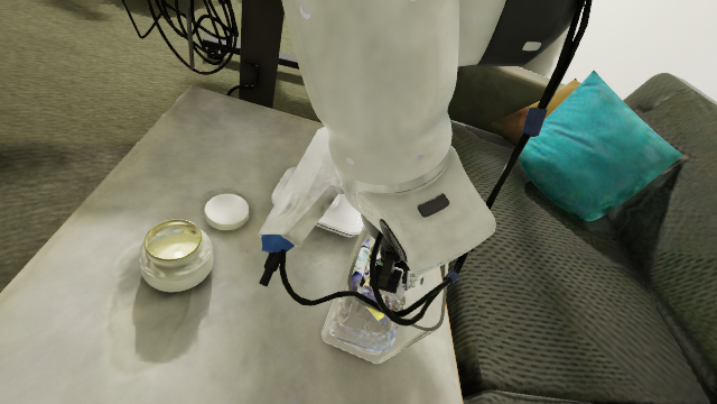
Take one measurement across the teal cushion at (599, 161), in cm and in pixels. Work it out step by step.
True size ~ 29.2 cm
Edge pixels: (551, 112), (633, 195)
Size in the image = sqrt((633 - 551)**2 + (195 - 112)**2) = 117 px
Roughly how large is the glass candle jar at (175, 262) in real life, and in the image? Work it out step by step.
True size ~ 8.8 cm
Edge pixels: (175, 219), (175, 291)
Size in the image = 291 - 219 = 72 px
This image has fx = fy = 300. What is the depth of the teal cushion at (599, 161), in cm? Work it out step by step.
Depth = focal length * true size / size in the image = 300 * 29.2 / 117 = 74.9 cm
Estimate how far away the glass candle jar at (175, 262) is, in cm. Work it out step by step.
Depth = focal length * true size / size in the image = 300 * 8.8 / 72 = 36.7 cm
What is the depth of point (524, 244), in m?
0.691
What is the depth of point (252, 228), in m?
0.474
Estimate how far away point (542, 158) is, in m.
0.773
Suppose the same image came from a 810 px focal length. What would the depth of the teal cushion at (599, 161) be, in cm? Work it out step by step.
Depth = focal length * true size / size in the image = 810 * 29.2 / 117 = 202.2 cm
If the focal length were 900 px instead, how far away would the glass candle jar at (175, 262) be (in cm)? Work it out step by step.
Depth = focal length * true size / size in the image = 900 * 8.8 / 72 = 110.0 cm
